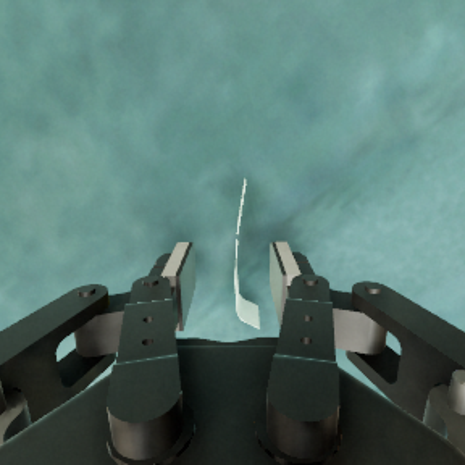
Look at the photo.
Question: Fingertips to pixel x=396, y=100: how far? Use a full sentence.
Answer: The straight-line distance between the gripper tips and pixel x=396, y=100 is 3.8 in.

